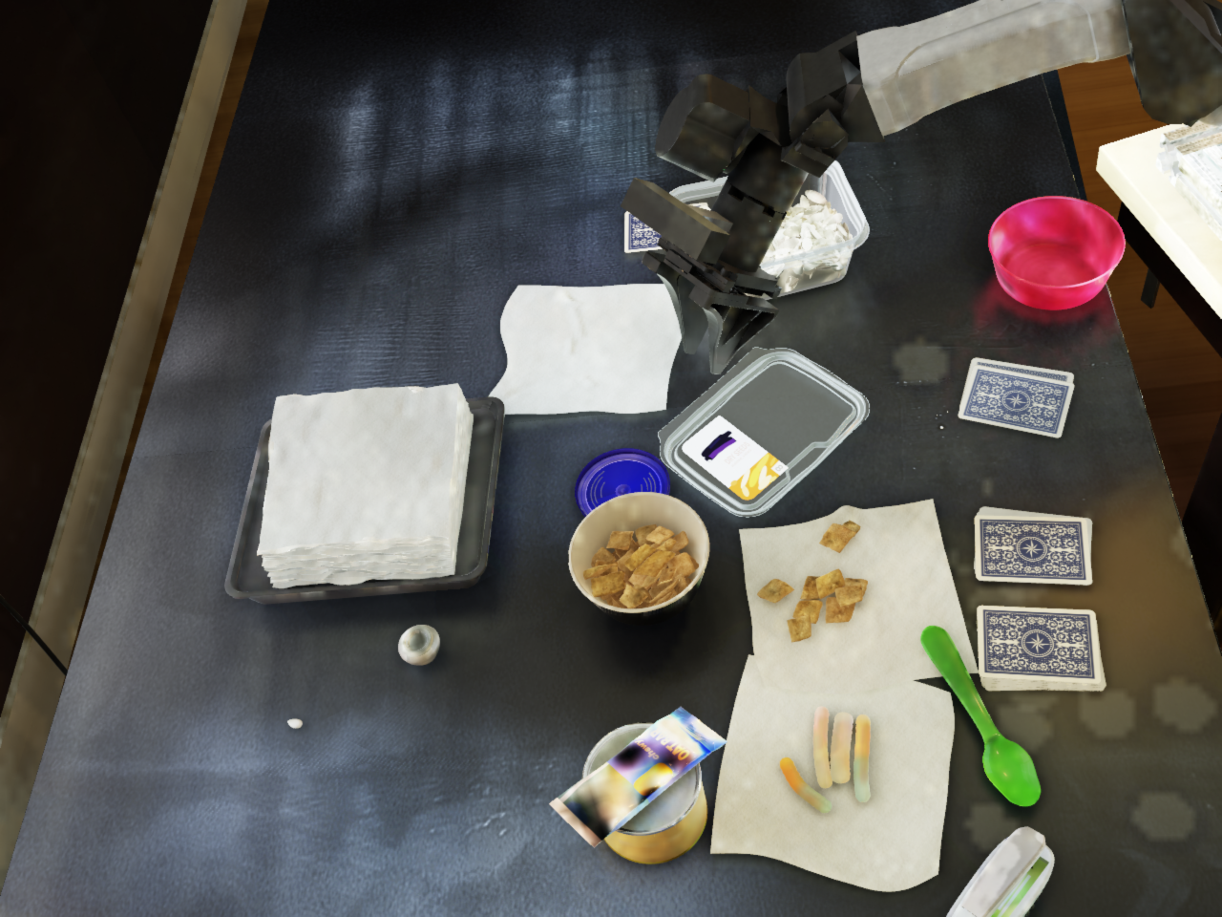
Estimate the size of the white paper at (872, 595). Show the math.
Physical size ≈ 16.4 cm
Opposite edges: (751, 615), (953, 582)
Size in the image = √((953 - 751)² + (615 - 582)²) = 205 px
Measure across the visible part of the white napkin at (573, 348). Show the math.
Physical size ≈ 17.1 cm
Opposite edges: (506, 349), (677, 348)
Size in the image = √((677 - 506)² + (349 - 348)²) = 171 px
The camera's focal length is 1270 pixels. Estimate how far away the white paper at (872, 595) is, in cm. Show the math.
Distance from the camera = focal length · physical size / size in the image = 1270 · 16.4 / 205 = 101.6 cm
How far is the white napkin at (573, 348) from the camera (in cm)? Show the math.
Distance from the camera = focal length · physical size / size in the image = 1270 · 17.1 / 171 = 127.0 cm
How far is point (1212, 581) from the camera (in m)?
1.387
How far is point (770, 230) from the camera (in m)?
1.028
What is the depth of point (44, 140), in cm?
215.8
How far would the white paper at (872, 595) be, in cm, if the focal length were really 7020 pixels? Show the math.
Distance from the camera = focal length · physical size / size in the image = 7020 · 16.4 / 205 = 561.6 cm
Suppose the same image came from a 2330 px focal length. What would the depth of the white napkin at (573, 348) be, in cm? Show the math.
Distance from the camera = focal length · physical size / size in the image = 2330 · 17.1 / 171 = 233.0 cm
